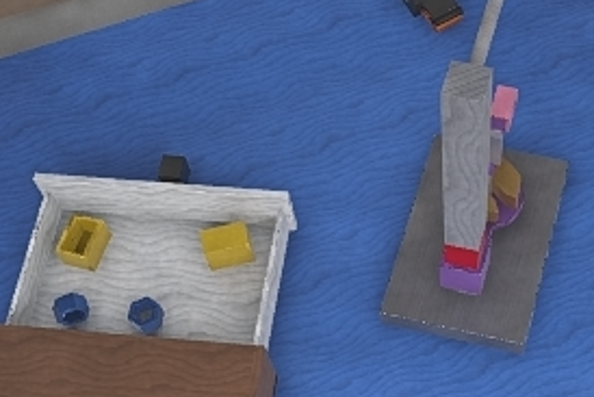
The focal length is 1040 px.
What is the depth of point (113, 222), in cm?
74.1
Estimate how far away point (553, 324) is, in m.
0.716
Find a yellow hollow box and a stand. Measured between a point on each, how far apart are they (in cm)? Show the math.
Yellow hollow box: pixel (83, 239), depth ~ 73.2 cm
Stand: pixel (458, 289), depth ~ 69.8 cm
Gap in the image plane ~ 26.5 cm
Depth gap = 73.2 - 69.8 = 3.4 cm
Distance = sqrt(gap in the image plane**2 + depth gap**2) = sqrt(26.5**2 + 3.4**2) = 26.7 cm
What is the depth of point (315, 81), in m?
0.806
